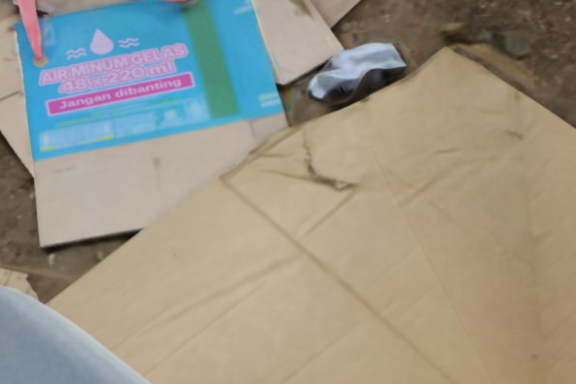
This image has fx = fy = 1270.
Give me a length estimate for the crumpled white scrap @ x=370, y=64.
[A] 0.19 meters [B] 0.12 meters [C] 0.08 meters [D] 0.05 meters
B
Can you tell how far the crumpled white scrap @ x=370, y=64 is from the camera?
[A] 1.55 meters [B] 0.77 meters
A
